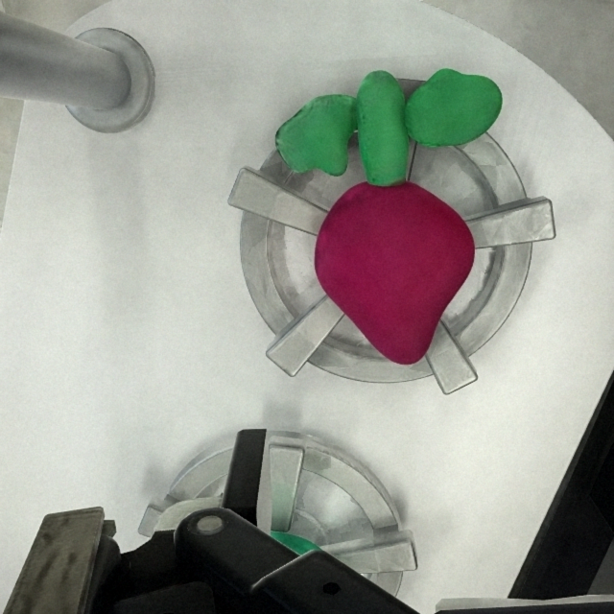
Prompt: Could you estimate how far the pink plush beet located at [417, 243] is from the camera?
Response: From where the picture was taken, the pink plush beet located at [417, 243] is about 23.8 centimetres away.

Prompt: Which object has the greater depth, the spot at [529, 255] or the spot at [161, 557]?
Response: As for the spot at [529, 255] and the spot at [161, 557], the farther away is the spot at [529, 255].

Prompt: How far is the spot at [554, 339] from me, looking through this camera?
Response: The spot at [554, 339] appears at a camera distance of 30.7 centimetres.

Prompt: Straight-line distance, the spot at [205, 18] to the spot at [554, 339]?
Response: From the spot at [205, 18] to the spot at [554, 339] it is 21.6 centimetres.

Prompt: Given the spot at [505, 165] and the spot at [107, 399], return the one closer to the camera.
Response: Of the two, the spot at [505, 165] and the spot at [107, 399], the one nearest the camera is the spot at [505, 165].

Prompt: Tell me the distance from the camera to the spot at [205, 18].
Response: The photo places the spot at [205, 18] at a depth of 28.1 centimetres.

